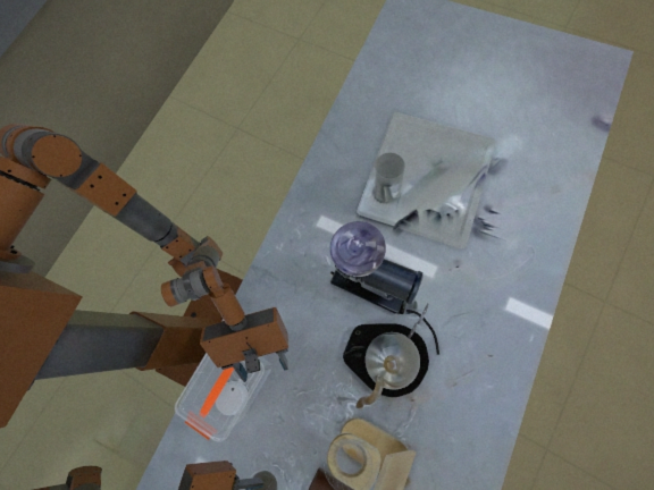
Taking depth into account, what's the distance between the metal cylinder located at (385, 185) and the white tray located at (441, 185)?

21 cm

what depth is the black coffee grinder located at (390, 288) at

82 cm

Which is farther from the spot the photo was taken from, the spot at pixel (38, 197) or the white tray located at (441, 185)?

the white tray located at (441, 185)

